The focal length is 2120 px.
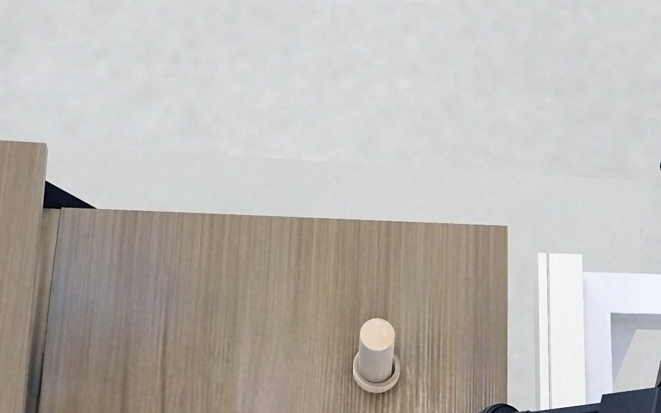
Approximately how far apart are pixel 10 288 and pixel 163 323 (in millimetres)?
179

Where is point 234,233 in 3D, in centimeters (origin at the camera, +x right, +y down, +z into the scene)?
(-8.7, 2.5, 192.0)

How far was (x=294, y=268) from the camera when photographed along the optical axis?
1.907 metres

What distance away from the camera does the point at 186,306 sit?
6.203 ft

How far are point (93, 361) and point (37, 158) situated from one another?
0.635 feet

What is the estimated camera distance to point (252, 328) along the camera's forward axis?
1.883 metres

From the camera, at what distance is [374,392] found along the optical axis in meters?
1.858

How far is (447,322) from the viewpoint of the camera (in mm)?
1887

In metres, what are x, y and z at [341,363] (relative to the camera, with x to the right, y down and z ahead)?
(0.010, 0.138, 1.870)

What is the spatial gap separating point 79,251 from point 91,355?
10.1 cm

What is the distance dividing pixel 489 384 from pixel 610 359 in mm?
130

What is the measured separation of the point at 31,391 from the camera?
6.099 feet

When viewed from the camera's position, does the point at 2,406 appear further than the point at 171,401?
No

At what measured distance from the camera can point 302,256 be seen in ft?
6.272

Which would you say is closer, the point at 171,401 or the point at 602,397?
the point at 602,397

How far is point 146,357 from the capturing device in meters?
1.870
